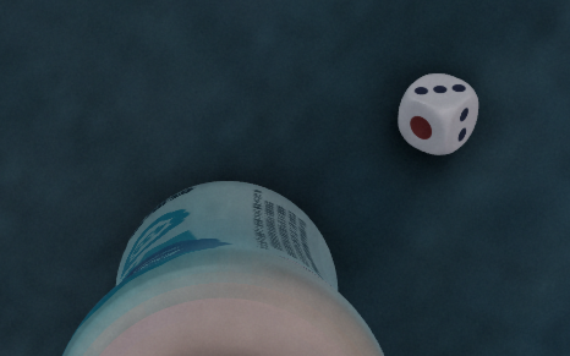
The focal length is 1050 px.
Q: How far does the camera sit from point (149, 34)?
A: 12.4 inches
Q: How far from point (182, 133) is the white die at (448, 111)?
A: 3.2 inches
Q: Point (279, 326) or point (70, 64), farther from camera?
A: point (70, 64)
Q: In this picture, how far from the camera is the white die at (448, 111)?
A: 11.7 inches
